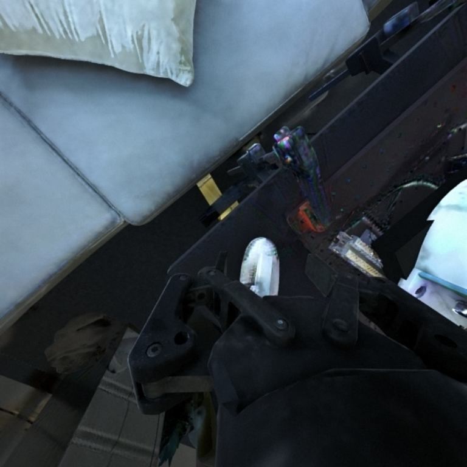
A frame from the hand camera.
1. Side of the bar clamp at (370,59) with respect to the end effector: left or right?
right
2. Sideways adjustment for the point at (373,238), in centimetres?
14.9 cm right
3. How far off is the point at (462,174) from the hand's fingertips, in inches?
roughly 9.3 in
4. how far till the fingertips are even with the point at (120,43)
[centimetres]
roughly 21.4 cm
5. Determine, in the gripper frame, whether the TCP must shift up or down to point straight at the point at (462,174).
up
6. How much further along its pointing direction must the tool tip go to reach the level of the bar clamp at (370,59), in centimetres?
roughly 15.3 cm
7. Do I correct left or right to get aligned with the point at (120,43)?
left
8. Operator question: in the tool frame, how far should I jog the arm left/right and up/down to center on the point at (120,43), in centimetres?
23.0 cm left, 30.4 cm up
